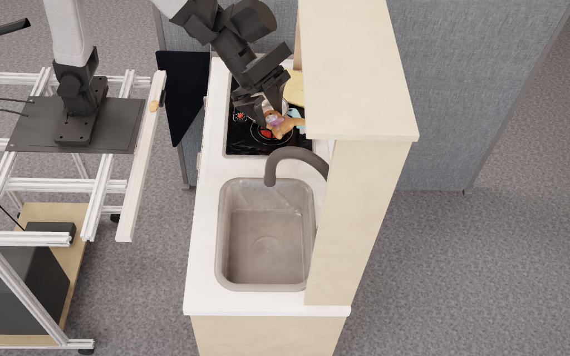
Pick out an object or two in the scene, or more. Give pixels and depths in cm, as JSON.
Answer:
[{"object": "tap spout", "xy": [317, 163], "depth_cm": 79.1}, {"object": "orange brown stuffed bunny", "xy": [271, 119], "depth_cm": 98.3}]

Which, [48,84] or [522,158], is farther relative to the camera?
[522,158]

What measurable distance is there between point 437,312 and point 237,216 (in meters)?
0.831

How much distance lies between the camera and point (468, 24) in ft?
4.126

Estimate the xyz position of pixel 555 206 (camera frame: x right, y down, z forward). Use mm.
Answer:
(984, 102, 1805)

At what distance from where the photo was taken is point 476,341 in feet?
4.834

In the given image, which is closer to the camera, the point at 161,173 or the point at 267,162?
the point at 267,162

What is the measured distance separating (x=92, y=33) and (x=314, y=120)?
6.882 ft

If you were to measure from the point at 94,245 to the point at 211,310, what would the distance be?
0.926 meters

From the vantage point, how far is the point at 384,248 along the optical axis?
1656 millimetres

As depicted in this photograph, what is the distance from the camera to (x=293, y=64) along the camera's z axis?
119.0 cm

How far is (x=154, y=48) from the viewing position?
2239 millimetres

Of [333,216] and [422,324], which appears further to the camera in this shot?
[422,324]

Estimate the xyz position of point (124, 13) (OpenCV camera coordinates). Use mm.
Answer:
(-772, -796, 2394)

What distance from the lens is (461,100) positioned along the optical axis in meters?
1.464

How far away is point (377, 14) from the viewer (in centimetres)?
62.1

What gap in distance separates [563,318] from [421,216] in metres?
0.528

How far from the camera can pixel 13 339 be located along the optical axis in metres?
1.320
